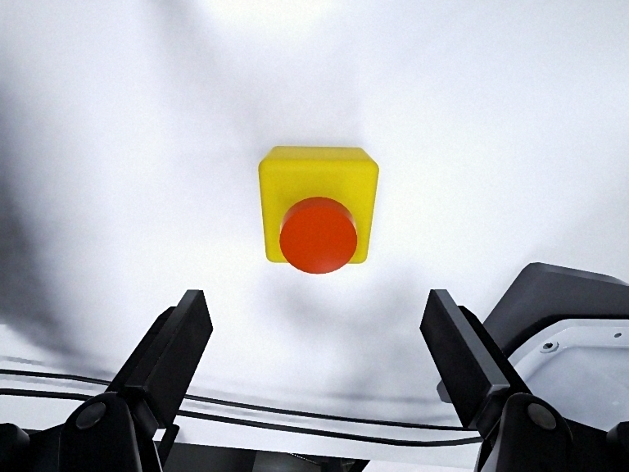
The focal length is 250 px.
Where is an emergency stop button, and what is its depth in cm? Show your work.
Position in the image: (334, 188)
Opposite edges: (262, 209), (373, 211)
Apparent size = √((373 − 262)² + (211 − 209)²) = 111 px
Physical size ≈ 6.7 cm
Distance from the camera = focal length × physical size / apparent size = 250 × 6.7 / 111 = 15.1 cm
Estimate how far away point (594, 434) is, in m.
0.058
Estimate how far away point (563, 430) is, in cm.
5.4
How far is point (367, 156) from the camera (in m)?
0.152
